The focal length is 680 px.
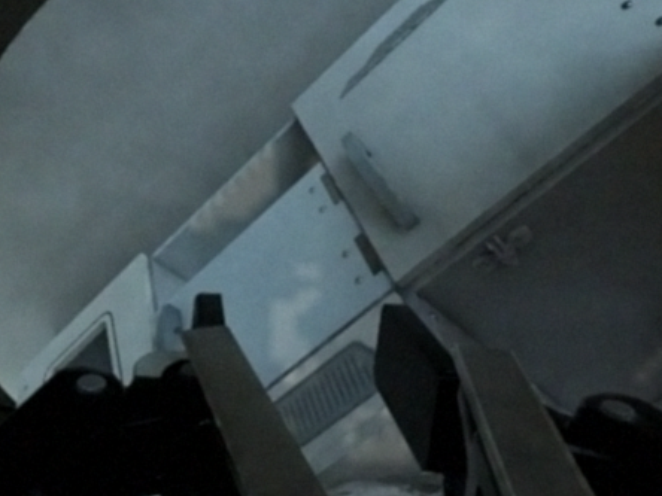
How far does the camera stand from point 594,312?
57.8cm

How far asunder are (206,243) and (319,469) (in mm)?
385

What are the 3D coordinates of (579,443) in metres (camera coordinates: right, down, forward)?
(0.039, 0.032, 0.132)

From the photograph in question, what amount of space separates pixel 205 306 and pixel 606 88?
401mm

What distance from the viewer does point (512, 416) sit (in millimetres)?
110

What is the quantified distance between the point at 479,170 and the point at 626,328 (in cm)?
18.5

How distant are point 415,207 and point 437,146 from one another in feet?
0.180

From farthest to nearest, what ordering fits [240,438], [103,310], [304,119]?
[103,310] > [304,119] > [240,438]

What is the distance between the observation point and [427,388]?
0.147 metres

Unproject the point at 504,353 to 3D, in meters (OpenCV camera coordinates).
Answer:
(0.028, 0.018, 0.130)

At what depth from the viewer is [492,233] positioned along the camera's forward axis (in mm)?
499

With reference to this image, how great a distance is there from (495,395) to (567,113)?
414 millimetres

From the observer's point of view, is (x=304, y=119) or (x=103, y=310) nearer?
(x=304, y=119)

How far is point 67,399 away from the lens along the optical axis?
0.108 metres

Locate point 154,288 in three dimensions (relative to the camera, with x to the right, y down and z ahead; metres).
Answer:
(-0.202, 0.045, 0.748)

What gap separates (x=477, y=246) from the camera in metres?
0.503

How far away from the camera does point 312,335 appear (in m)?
0.540

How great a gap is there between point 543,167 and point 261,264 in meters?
0.252

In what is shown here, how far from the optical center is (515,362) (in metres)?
0.127

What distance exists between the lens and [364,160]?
553 millimetres

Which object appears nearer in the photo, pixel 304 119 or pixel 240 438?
pixel 240 438

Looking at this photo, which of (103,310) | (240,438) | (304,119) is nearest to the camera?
(240,438)
